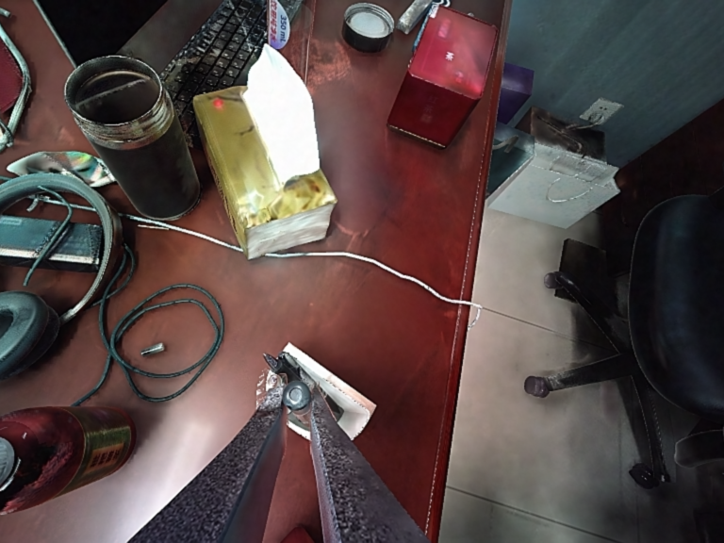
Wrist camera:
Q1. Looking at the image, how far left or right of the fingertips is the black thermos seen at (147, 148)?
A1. 5.7 in left

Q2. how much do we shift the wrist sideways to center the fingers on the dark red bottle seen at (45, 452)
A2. 6.2 in left

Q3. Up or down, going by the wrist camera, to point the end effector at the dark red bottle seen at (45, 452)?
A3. down

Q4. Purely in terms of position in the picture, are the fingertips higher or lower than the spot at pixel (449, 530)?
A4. higher

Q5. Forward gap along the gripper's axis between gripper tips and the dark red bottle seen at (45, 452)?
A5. 1.6 in

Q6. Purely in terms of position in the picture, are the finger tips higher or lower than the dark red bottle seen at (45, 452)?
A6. higher

